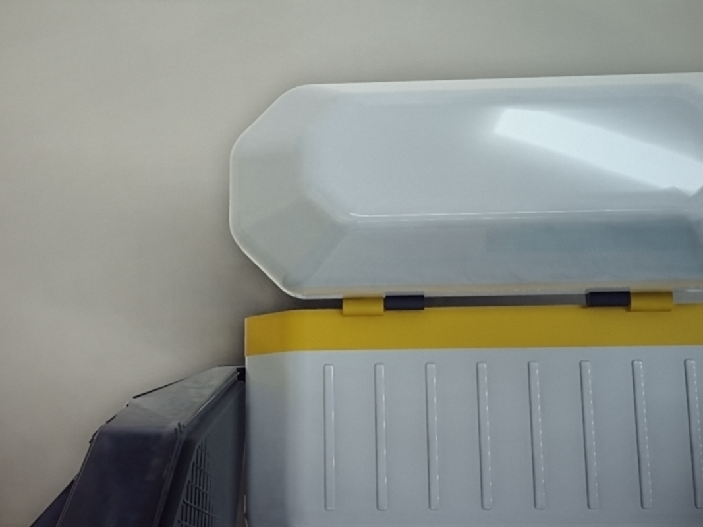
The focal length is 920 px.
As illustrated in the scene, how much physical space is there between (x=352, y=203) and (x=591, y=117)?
2.2 cm

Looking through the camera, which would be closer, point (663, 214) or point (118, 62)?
point (663, 214)

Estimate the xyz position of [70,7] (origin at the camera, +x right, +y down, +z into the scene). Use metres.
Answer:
(-0.038, -0.034, 0.123)

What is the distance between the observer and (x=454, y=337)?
91 millimetres

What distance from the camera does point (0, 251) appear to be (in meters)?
0.117

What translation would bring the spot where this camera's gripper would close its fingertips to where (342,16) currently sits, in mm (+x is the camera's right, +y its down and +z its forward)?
(-17, -44, 14)

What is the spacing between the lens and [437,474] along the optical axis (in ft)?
0.291

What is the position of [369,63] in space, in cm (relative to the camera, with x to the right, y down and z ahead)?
(0.2, -2.6, 12.0)

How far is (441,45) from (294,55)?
0.063 feet

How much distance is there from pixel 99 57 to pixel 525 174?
0.067m

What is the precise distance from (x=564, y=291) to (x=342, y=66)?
0.154 ft

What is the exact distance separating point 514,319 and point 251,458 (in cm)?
3.0

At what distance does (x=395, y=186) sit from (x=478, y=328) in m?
0.020

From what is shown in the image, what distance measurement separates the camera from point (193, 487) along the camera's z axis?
0.076 metres

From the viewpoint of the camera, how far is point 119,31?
122 mm

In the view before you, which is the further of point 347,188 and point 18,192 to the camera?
point 18,192

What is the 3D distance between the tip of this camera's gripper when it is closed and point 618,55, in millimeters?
44

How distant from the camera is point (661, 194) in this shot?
7.8cm

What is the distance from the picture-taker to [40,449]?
0.370 ft

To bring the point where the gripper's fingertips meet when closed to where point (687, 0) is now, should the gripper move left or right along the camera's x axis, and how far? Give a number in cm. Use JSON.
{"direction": "right", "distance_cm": 2.7}

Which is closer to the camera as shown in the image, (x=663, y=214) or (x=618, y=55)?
(x=663, y=214)

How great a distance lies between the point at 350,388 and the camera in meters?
0.091

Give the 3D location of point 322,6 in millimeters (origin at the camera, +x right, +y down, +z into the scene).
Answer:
(-4, -34, 121)

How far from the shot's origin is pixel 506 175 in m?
0.079
